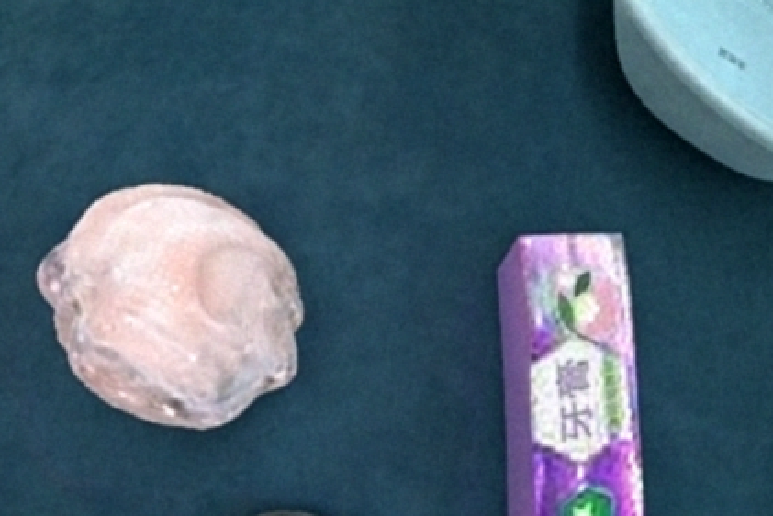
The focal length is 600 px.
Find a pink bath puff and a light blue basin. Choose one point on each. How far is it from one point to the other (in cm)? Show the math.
Pink bath puff: at (134, 307), depth ≈ 23.0 cm
Light blue basin: at (694, 32), depth ≈ 36.3 cm
Offset in the image plane ≈ 37.6 cm
Depth offset = 36.3 - 23.0 = 13.3 cm
Straight-line distance = √(offset in the image plane² + depth offset²) = √(37.6² + 13.3²) = 39.9 cm
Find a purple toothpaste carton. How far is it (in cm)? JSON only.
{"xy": [573, 507], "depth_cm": 22.5}
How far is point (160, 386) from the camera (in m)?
0.228
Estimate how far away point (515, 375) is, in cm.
27.2
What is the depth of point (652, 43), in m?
0.263
